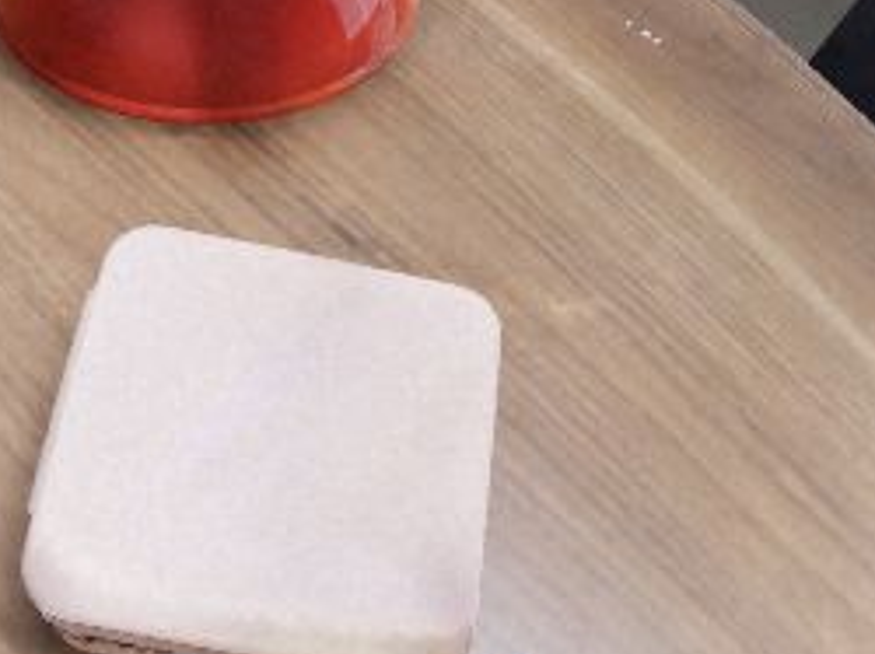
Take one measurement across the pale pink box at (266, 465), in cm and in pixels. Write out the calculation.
Actual span: about 9.9 cm
Edges: (49, 424), (486, 508)
Apparent span = sqrt((486 - 49)^2 + (508 - 424)^2) = 445 px
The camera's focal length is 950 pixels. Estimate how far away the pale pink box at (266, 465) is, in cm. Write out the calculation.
Distance from the camera = focal length * actual span / apparent span = 950 * 9.9 / 445 = 21.1 cm
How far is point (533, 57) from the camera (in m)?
0.335
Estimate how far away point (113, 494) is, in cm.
19.4
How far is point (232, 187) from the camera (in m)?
0.289
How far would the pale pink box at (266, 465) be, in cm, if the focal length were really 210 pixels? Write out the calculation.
Distance from the camera = focal length * actual span / apparent span = 210 * 9.9 / 445 = 4.7 cm
